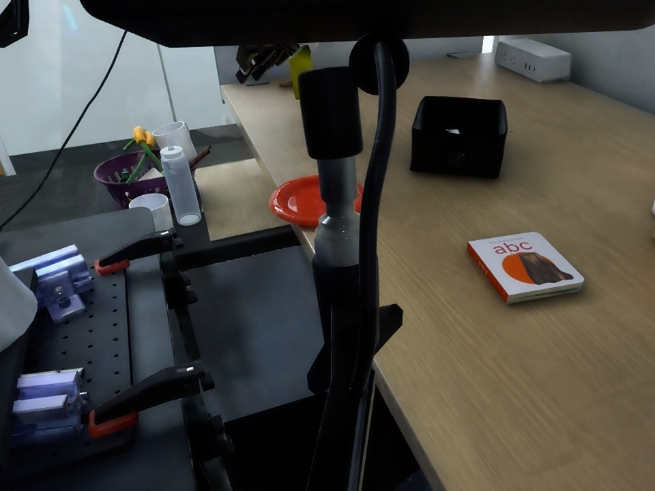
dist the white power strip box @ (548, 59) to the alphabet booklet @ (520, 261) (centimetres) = 73.7
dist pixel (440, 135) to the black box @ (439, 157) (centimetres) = 3.3
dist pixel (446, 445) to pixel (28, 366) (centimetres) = 42.5
